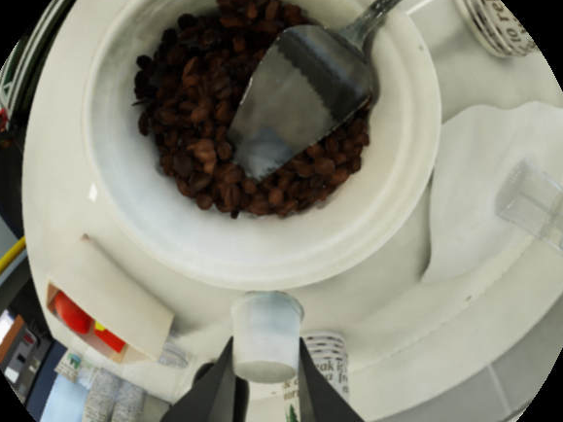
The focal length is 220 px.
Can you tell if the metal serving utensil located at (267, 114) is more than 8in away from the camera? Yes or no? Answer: no
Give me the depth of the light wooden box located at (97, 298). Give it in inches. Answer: 5.3in
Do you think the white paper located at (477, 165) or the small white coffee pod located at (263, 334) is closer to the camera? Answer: the small white coffee pod
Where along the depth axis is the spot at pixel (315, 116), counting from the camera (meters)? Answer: 0.089m
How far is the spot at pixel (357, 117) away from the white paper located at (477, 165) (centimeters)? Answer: 12.8cm
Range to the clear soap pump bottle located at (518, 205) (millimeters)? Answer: 112mm
